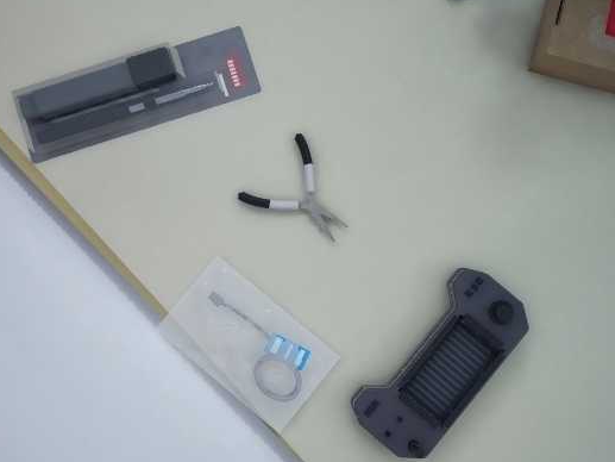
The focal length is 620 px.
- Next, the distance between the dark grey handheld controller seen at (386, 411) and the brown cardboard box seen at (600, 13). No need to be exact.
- Around 50 centimetres, point to point.
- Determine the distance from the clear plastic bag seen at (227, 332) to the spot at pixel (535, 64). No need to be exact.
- About 47 centimetres apart.
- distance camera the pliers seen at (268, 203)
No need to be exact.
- 72 centimetres or so.
